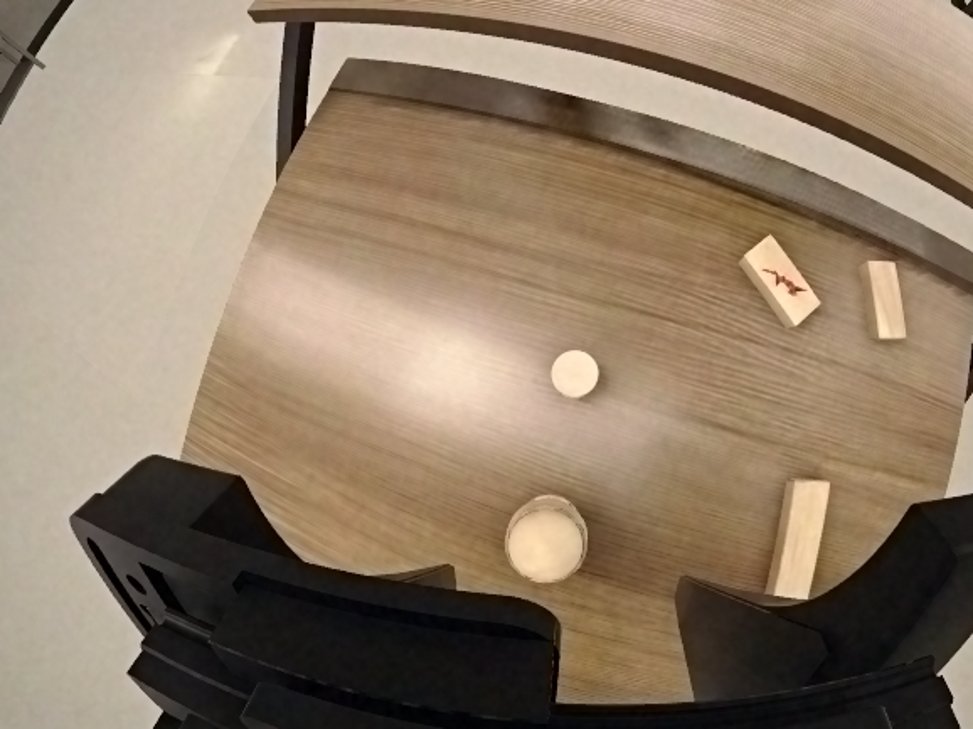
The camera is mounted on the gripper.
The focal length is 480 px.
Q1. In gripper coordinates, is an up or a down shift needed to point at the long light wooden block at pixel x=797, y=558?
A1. Down.

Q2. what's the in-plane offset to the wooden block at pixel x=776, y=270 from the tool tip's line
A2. Right by 0.143m, then up by 0.058m.

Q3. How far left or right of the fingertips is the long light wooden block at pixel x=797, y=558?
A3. Right by 0.162m.

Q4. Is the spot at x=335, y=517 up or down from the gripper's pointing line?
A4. Down.

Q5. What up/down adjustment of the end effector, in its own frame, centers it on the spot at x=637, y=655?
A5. Down by 0.190m.

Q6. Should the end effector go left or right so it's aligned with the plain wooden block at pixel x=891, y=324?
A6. Right.

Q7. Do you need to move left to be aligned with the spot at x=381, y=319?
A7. Yes.

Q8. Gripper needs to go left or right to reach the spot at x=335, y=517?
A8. Left.

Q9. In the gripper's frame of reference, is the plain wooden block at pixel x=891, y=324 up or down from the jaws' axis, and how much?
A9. Up by 0.027m.

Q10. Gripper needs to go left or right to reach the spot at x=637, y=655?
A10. Right.

